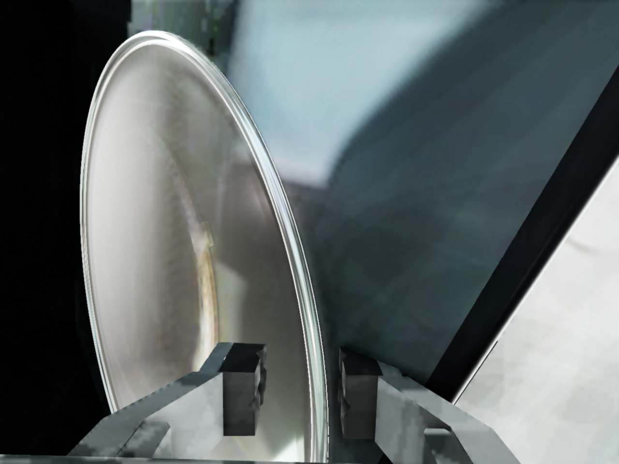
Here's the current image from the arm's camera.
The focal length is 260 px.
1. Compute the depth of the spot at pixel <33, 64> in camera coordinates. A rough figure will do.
0.26 metres
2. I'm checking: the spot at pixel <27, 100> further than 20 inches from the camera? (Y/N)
N
